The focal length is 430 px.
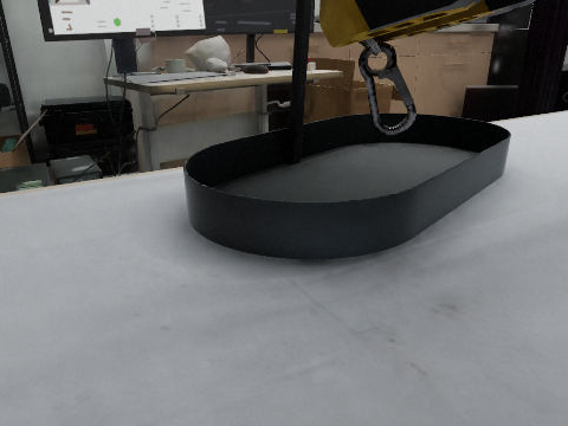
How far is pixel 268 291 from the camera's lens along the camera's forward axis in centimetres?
18.8

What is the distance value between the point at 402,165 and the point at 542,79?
1.267m

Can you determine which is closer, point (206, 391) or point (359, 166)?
point (206, 391)

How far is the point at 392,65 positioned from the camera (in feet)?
0.721

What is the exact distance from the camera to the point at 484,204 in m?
0.289

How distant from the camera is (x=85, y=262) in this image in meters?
0.213

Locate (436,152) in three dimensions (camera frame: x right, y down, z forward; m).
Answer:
(0.141, -0.057, 0.410)

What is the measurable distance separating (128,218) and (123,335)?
0.124m

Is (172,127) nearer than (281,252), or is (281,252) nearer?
(281,252)

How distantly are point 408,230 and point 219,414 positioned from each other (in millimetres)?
144

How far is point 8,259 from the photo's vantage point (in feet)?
0.704

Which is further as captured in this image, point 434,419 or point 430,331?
point 430,331

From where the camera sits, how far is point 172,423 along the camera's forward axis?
122 mm

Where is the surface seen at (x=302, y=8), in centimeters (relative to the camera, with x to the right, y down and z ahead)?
(1.3, -15.2, 32.1)

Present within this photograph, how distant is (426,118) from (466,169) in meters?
0.177

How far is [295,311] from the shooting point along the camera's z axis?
174mm

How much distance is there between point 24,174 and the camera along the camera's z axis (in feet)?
4.652
